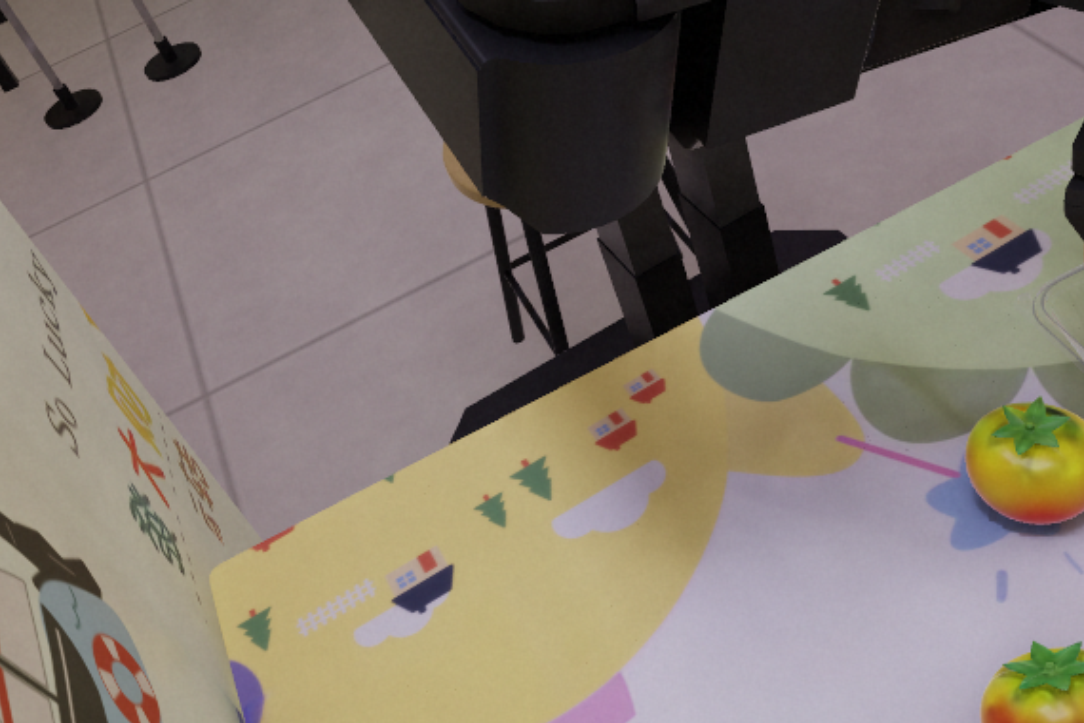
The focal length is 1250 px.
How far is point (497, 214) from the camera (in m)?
1.84
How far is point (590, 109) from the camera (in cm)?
45.2
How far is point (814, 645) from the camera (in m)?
0.70
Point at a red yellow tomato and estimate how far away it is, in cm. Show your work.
Location: (1041, 449)
Edges: (1007, 517), (1063, 409)
Size in pixels = √((1063 − 1007)² + (517 − 409)²) = 122 px
Physical size ≈ 6.8 cm
Distance = focal length × physical size / size in pixels = 1250 × 6.8 / 122 = 69.7 cm
